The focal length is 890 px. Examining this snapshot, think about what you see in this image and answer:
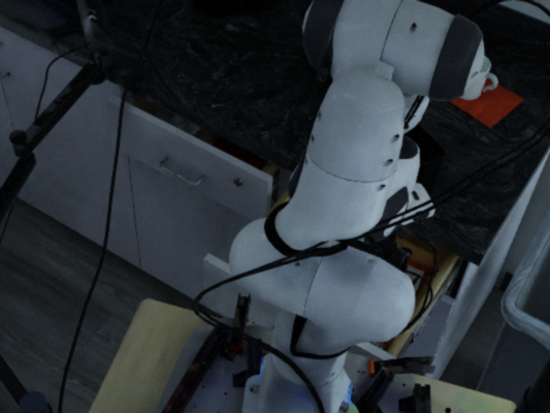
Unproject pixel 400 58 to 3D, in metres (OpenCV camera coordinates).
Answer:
(0.145, -0.171, 1.032)

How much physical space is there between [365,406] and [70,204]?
1400mm

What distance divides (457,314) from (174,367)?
33.24 inches

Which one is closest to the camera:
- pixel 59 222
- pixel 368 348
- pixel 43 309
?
pixel 368 348

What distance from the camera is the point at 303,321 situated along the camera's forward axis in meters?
1.250

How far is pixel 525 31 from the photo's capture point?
81.95 inches

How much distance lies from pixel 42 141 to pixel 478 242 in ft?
4.166

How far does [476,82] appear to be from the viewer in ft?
6.464

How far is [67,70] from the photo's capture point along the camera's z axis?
7.031ft

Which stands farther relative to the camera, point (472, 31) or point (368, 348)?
point (368, 348)

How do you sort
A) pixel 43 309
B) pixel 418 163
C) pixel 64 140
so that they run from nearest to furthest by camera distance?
pixel 418 163 < pixel 64 140 < pixel 43 309

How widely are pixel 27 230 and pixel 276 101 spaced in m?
1.171

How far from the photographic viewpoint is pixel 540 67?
210.2 centimetres

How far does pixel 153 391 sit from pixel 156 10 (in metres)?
1.042

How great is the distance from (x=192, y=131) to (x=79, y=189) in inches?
21.95

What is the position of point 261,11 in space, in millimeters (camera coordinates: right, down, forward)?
(-33, -477, 2184)

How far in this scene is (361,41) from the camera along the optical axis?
3.403ft

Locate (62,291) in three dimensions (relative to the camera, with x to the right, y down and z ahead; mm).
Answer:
(-637, 255, 2658)

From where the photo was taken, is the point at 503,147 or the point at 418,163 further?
the point at 503,147

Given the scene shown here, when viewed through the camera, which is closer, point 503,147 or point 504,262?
point 503,147

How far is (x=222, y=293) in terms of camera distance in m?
1.807

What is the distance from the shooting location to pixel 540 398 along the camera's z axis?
1.083 m

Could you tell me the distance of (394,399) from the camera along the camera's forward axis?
1496mm
